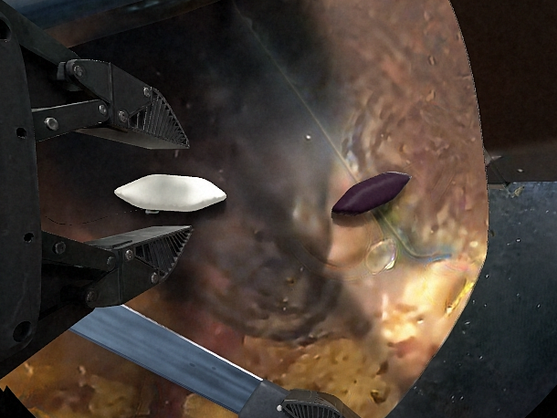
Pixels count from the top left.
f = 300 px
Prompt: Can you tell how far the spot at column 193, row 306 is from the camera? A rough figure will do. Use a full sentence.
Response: The spot at column 193, row 306 is at a depth of 23 centimeters.

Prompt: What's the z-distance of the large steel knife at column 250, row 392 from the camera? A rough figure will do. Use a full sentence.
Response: The distance between the camera and the large steel knife at column 250, row 392 comes out to 24 centimeters.

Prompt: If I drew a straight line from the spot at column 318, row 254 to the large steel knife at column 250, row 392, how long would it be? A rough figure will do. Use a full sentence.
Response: Going straight from the spot at column 318, row 254 to the large steel knife at column 250, row 392 covers 12 centimeters.

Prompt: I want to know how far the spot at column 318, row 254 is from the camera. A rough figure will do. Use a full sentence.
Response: In camera coordinates, the spot at column 318, row 254 has a depth of 25 centimeters.

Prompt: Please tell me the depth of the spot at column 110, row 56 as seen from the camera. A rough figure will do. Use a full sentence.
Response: By my estimate, the spot at column 110, row 56 is 21 centimeters from the camera.

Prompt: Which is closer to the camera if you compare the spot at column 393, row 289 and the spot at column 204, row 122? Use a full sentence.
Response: For the spot at column 393, row 289 versus the spot at column 204, row 122, closer to the camera is the spot at column 204, row 122.

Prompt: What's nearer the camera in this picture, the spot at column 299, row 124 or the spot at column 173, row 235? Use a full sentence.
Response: Comparing how far the spot at column 299, row 124 and the spot at column 173, row 235 are from the camera, the nearer is the spot at column 173, row 235.

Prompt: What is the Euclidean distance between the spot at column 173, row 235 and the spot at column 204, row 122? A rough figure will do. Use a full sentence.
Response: As the crow flies, the spot at column 173, row 235 to the spot at column 204, row 122 is 10 centimeters.

